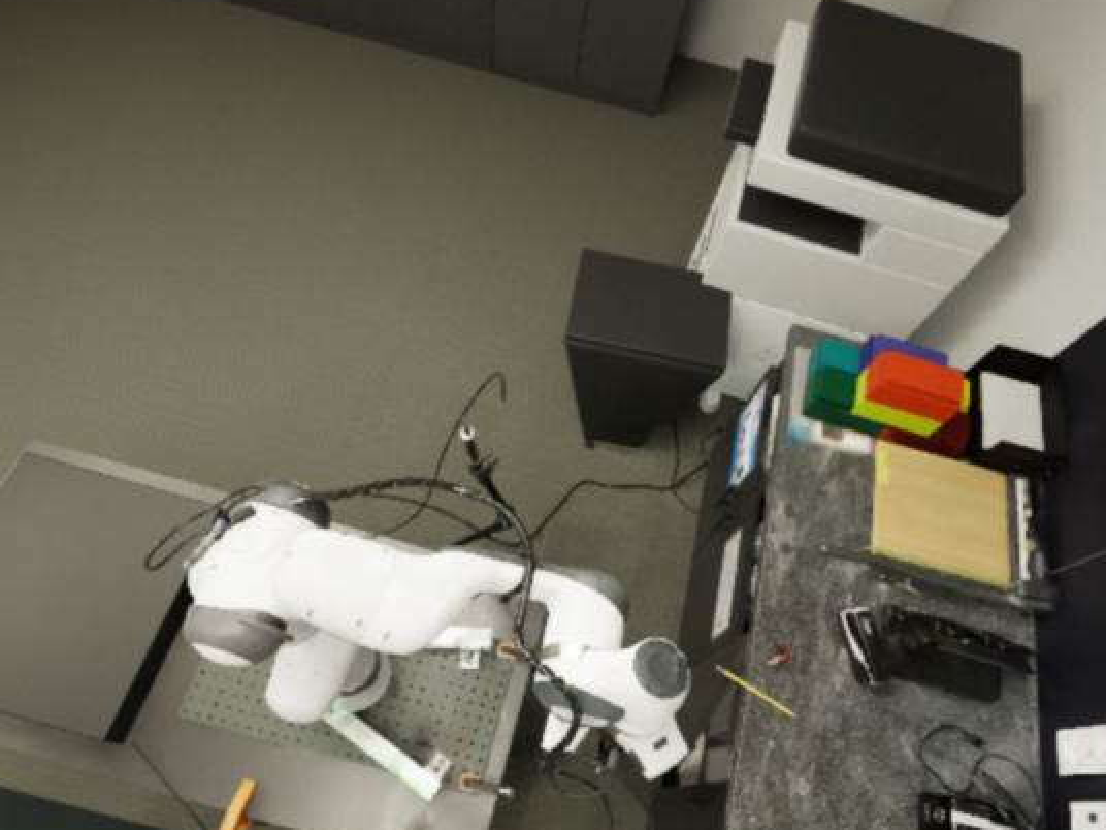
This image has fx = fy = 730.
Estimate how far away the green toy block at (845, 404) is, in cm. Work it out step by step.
True size ≈ 12.1 cm
Edges: (839, 427), (854, 378)
Size in pixels = sqrt((854 - 839)^2 + (427 - 378)^2) = 51 px
Depth = focal length * true size / size in pixels = 730 * 12.1 / 51 = 173.2 cm
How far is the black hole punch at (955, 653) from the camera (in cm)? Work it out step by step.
True size ≈ 15.7 cm
Edges: (944, 691), (964, 623)
Size in pixels = sqrt((964 - 944)^2 + (691 - 623)^2) = 71 px
Depth = focal length * true size / size in pixels = 730 * 15.7 / 71 = 161.4 cm
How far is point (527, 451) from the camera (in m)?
2.63
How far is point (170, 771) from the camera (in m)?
1.40
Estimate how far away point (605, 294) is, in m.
2.23
